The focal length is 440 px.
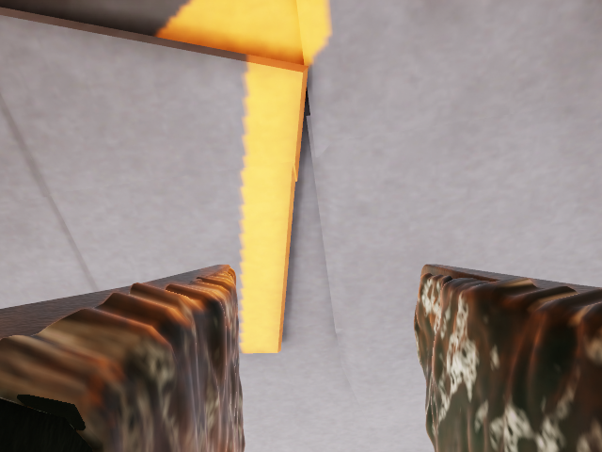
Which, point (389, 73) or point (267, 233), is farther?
point (267, 233)

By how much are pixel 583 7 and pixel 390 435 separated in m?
0.170

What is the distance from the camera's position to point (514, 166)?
11.9 centimetres

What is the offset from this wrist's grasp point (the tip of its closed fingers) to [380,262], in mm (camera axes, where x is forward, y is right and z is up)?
(52, 20, 3)

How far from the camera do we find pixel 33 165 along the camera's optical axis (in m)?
0.115

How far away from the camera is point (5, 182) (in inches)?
4.64

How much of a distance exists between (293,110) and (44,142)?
6.5 centimetres

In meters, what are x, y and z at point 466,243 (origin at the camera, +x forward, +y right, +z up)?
(0.133, 0.049, -0.005)

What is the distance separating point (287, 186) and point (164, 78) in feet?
0.135

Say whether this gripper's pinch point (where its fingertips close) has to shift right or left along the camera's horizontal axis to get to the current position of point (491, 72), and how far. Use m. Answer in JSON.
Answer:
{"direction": "right", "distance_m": 0.040}

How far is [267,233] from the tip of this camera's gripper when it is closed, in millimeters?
47

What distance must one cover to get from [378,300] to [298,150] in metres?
0.059

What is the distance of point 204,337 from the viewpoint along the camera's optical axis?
38 mm

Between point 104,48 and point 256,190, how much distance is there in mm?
50

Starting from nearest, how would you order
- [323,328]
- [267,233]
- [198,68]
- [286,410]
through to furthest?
[198,68] < [267,233] < [323,328] < [286,410]

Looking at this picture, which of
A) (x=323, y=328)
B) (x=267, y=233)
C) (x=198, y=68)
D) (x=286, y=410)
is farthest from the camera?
(x=286, y=410)

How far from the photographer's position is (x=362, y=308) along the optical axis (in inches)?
5.79

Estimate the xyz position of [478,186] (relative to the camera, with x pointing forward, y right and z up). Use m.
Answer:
(0.123, 0.048, 0.011)

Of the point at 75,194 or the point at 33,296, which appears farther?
the point at 33,296

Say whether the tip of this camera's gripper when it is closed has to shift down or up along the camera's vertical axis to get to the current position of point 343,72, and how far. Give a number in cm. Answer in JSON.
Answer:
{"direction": "up", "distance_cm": 5.0}

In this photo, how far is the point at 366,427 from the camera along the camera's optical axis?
0.190 m

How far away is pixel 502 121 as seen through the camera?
0.113m

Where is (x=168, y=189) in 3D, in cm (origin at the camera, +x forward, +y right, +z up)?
(12.0, -3.6, 1.0)

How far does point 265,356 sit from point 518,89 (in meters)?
0.119

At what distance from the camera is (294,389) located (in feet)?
0.576

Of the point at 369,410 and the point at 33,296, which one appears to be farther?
the point at 369,410

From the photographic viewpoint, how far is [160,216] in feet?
0.409
